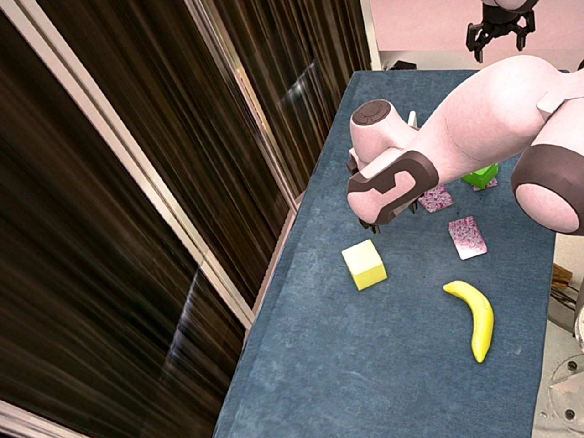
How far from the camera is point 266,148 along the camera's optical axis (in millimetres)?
1969

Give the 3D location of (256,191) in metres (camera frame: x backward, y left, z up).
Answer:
(-1.942, 0.127, 0.098)

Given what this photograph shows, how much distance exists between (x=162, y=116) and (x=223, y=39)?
39.4 cm

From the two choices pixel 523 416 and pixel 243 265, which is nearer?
pixel 523 416

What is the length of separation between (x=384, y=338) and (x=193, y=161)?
739 millimetres

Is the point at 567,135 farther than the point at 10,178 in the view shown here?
No

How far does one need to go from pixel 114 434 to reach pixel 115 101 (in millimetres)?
739

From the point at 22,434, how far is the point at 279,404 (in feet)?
1.575

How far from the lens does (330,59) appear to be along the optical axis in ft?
6.432

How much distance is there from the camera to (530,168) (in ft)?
1.689

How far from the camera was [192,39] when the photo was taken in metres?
1.507

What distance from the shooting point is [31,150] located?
38.02 inches

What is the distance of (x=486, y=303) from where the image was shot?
42.81 inches

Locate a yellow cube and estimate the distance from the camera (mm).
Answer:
(364,253), 1187 mm

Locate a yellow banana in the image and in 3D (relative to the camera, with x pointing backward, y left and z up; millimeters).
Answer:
(484, 332), at (-1050, -375, -222)

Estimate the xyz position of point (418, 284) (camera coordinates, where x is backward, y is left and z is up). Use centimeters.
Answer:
(-118.8, -27.9, -14.4)

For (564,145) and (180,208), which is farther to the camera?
(180,208)

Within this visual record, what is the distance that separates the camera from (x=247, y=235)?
1900 millimetres

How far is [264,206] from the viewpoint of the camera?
2013 millimetres
